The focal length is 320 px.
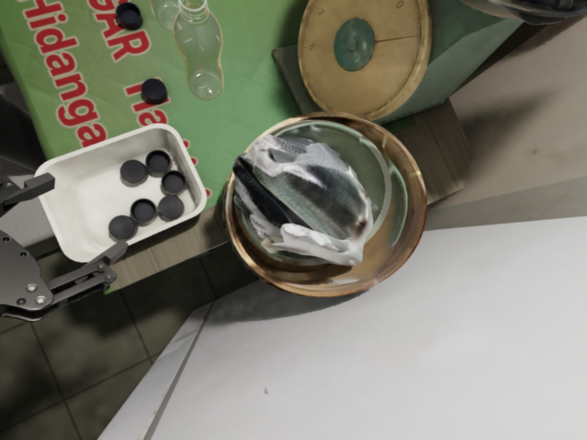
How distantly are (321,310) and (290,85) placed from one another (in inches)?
16.25

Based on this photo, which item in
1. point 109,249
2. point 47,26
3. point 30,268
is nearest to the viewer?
point 30,268

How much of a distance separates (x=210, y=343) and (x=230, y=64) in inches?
20.55

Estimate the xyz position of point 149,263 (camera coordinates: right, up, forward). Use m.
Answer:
(-0.241, -0.073, 0.542)

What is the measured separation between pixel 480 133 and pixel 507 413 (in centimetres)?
66.0

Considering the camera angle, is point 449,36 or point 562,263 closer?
point 562,263

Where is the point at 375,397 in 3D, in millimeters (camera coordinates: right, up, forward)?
(58, -126, 228)

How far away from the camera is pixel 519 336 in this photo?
22.5 cm

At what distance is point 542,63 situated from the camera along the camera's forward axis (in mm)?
591

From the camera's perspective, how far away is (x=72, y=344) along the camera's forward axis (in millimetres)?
1138

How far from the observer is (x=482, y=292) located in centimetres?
31.5

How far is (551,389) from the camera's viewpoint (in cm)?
17.0

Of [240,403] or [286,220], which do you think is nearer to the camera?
[240,403]

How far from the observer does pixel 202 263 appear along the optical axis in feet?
4.093

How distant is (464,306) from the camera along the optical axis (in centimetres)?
30.3

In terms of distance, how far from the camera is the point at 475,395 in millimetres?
190

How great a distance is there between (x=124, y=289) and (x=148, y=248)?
0.774 metres
